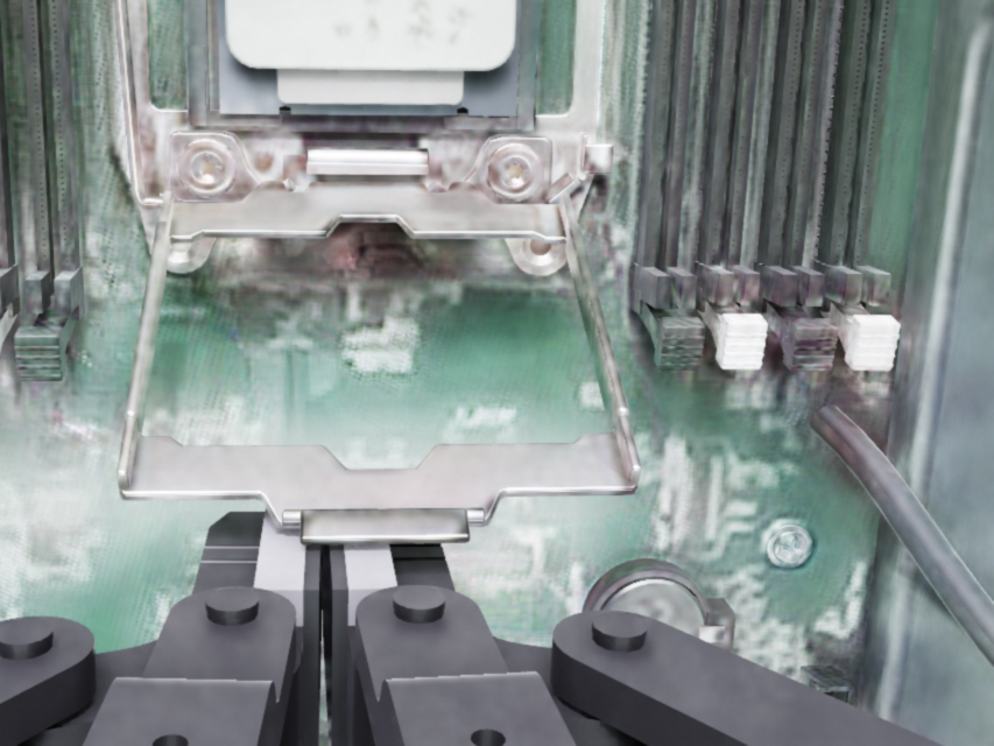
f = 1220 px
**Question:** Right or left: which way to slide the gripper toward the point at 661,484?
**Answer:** right

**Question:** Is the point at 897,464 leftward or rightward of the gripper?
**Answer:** right

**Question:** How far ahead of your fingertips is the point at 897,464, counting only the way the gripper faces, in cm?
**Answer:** about 4.7 centimetres

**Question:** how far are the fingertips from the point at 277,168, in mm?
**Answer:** about 66 millimetres

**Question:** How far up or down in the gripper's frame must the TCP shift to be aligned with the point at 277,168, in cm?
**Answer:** up 4.5 centimetres

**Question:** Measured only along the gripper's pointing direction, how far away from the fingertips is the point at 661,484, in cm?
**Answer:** about 4.9 centimetres

